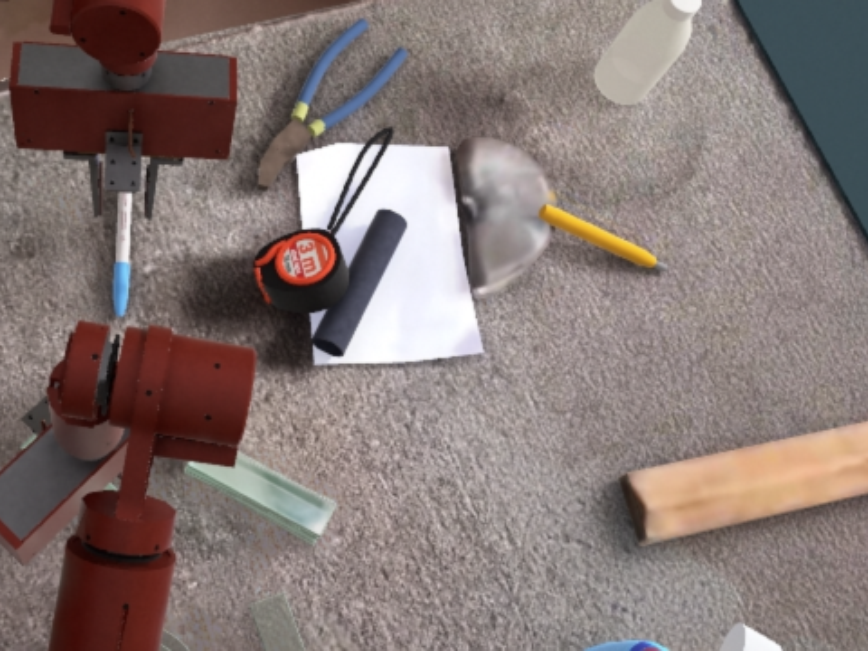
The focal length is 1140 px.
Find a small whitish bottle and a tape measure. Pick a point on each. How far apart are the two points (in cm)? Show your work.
Small whitish bottle: at (637, 40), depth ≈ 105.4 cm
Tape measure: at (297, 279), depth ≈ 96.2 cm
Offset in the image plane ≈ 38.5 cm
Depth offset = 105.4 − 96.2 = 9.2 cm
Total distance = √(offset in the image plane² + depth offset²) = √(38.5² + 9.2²) = 39.6 cm
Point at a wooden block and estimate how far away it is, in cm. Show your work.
Location: (782, 463)
Opposite edges: (748, 446), (764, 517)
Span in pixels = √((764 − 748)² + (517 − 446)²) = 73 px
Actual span ≈ 6.2 cm
Depth = focal length × actual span / span in pixels = 1140 × 6.2 / 73 = 96.8 cm
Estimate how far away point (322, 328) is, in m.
0.98
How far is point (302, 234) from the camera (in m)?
0.98
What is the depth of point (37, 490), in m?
0.71
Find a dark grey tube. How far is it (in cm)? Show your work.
Location: (378, 250)
Opposite edges: (325, 352), (395, 211)
Span in pixels = √((395 − 325)² + (352 − 211)²) = 157 px
Actual span ≈ 14.2 cm
Depth = focal length × actual span / span in pixels = 1140 × 14.2 / 157 = 103.1 cm
